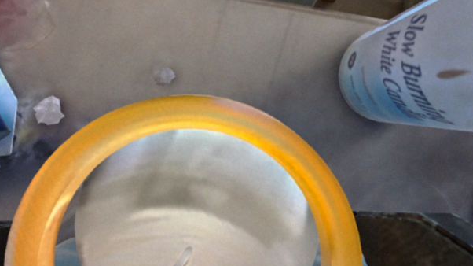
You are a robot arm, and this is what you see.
Is the separation between the scrap located at (45,115) and the tool tip below 300 mm? Yes or no?
yes
With respect to the gripper, is the point at (419,123) located on the left or on the right?
right
Give the distance from the end effector fingertips to the point at (430,27). [millimetres]
111 mm
In the gripper's frame, what's the up/down move from the current aim to the point at (8,131)? [millimetres]
up: 12 mm
Where does the point at (8,131) sit laterally compared with the fingertips? [millimetres]
left: 146 mm
To aim straight at the point at (419,123), how far up or down in the gripper's frame should the gripper travel? [millimetres]
up: 22 mm
